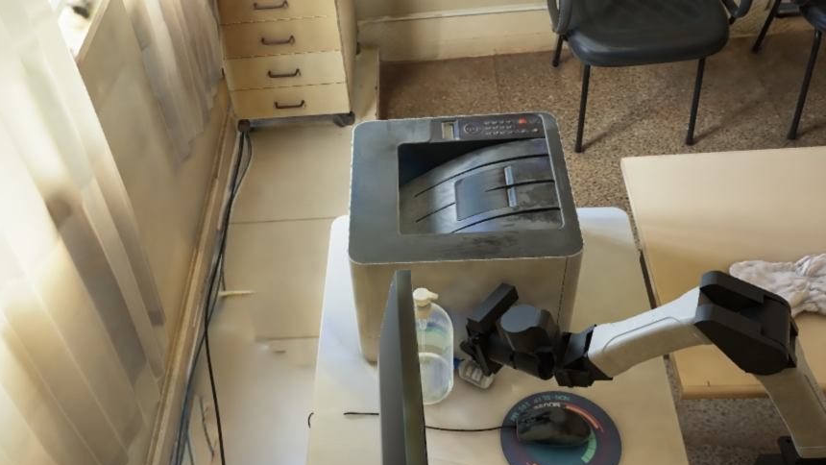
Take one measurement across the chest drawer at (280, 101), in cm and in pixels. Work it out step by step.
Real size ≈ 42.2 cm
Edges: (232, 104), (347, 97)
Size in pixels = √((347 - 232)² + (104 - 97)²) = 115 px
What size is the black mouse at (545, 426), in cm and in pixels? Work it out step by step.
Real size ≈ 12.9 cm
Edges: (510, 426), (590, 426)
Size in pixels = 590 - 510 = 80 px
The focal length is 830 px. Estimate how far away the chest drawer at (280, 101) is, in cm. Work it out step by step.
Depth = focal length · real size / size in pixels = 830 · 42.2 / 115 = 304.6 cm
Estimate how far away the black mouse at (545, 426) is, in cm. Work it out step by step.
Depth = focal length · real size / size in pixels = 830 · 12.9 / 80 = 133.8 cm
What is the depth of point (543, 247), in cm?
131.0
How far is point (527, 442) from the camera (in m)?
1.37
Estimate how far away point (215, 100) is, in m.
2.94
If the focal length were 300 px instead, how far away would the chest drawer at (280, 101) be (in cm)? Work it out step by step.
Depth = focal length · real size / size in pixels = 300 · 42.2 / 115 = 110.1 cm
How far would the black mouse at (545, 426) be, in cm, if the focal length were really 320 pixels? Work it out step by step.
Depth = focal length · real size / size in pixels = 320 · 12.9 / 80 = 51.6 cm
